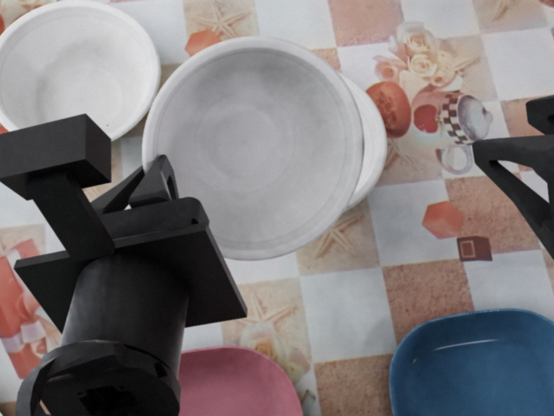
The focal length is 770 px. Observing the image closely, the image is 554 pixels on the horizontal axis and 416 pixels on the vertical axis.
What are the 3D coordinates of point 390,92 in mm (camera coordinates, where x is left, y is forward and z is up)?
(-97, 660, 98)

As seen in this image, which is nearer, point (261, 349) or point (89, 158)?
point (89, 158)

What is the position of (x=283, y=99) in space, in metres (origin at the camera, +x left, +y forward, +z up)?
(-0.004, 0.502, 0.070)

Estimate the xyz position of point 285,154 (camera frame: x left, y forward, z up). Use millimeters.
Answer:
(-6, 512, 35)

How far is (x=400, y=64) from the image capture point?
26.39 inches

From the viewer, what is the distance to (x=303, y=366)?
57.0 cm

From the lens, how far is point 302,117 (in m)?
0.505

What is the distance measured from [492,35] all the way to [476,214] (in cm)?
17.3

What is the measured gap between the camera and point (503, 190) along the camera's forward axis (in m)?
0.424

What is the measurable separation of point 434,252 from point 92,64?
1.056 feet

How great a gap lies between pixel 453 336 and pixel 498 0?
0.316 meters

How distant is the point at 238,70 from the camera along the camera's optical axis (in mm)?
484

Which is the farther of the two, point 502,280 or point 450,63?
point 450,63

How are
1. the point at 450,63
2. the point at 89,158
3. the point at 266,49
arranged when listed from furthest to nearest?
the point at 450,63
the point at 266,49
the point at 89,158

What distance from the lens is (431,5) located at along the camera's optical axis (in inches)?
27.39

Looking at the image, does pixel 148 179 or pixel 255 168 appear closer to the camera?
pixel 148 179

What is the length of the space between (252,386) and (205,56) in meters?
0.246

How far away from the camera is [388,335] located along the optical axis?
1.914 feet

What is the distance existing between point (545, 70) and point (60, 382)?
0.514 meters

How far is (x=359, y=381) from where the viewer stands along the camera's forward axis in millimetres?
569

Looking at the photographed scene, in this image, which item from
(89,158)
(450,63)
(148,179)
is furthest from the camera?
(450,63)

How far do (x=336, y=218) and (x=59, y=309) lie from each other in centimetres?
17.8

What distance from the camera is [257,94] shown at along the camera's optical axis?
19.63 inches
